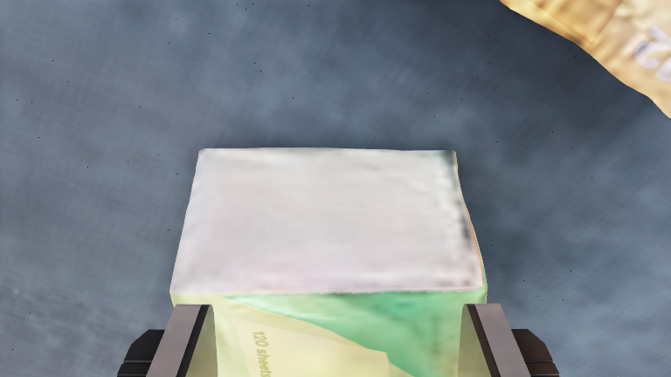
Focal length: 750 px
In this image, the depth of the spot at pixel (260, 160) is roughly 26.4 cm.
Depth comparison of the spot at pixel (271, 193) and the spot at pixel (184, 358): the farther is the spot at pixel (271, 193).
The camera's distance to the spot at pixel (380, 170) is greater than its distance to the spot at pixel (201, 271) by 3.6 cm.
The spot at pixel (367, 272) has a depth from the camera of 22.1 cm.
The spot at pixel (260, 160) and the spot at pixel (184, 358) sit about 14.1 cm from each other.
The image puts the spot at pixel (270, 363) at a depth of 24.1 cm.
